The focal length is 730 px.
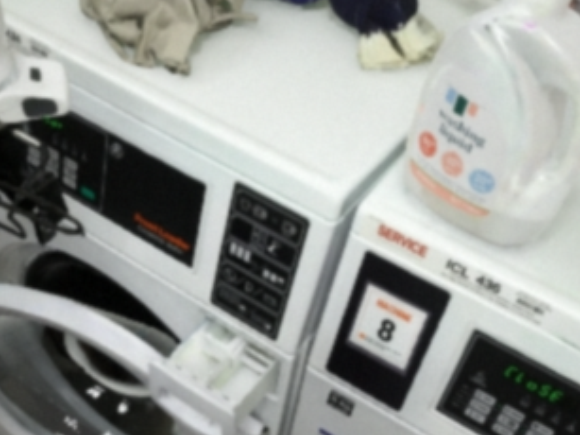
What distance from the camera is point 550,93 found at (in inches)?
27.67

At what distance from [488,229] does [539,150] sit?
105 millimetres

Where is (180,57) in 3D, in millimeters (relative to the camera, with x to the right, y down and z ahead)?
(-138, -203, 946)

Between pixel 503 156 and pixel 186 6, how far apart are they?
1.556ft

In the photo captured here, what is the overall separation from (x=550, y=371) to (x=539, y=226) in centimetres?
15.6

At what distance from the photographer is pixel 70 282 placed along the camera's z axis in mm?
1404

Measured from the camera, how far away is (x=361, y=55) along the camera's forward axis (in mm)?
1031

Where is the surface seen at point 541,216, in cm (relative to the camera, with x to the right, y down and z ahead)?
(26.4, -0.1, 75.1)

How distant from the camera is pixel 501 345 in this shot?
78.0cm

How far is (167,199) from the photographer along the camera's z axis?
3.136ft

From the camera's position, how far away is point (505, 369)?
79.0cm

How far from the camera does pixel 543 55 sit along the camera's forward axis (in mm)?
662

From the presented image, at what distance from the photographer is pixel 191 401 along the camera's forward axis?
3.063 ft
